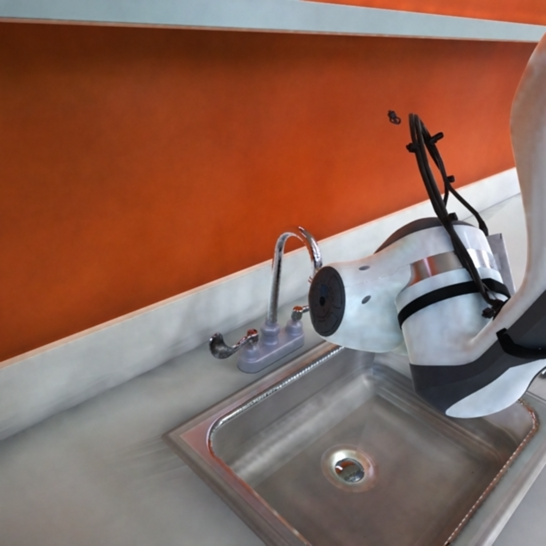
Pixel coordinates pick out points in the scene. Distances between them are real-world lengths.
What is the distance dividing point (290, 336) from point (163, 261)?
0.818 feet

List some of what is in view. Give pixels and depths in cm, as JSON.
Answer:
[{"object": "faucet spout", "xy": [304, 234], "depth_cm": 67.6}, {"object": "faucet handle", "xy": [218, 347], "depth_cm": 68.3}]

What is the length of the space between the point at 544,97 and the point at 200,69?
1.587 feet

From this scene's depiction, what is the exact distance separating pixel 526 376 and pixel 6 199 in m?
0.53

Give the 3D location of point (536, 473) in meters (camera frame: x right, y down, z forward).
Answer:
(0.337, 0.257, 0.639)

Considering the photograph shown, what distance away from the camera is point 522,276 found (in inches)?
45.04

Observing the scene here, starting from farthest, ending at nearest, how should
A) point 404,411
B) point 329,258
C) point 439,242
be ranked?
point 329,258 → point 404,411 → point 439,242

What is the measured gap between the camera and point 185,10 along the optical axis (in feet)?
1.28

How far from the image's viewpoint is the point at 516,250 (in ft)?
4.19

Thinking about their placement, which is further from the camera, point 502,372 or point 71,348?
point 71,348

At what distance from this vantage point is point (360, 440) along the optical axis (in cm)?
81.9

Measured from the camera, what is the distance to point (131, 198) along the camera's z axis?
0.65m

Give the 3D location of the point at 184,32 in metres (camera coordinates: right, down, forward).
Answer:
(-0.108, -0.294, 0.610)

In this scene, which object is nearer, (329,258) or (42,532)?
(42,532)

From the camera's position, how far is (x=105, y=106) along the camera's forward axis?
575 mm

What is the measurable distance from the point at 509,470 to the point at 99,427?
1.754 ft

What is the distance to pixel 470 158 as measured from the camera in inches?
53.04

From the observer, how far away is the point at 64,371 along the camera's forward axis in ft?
2.15
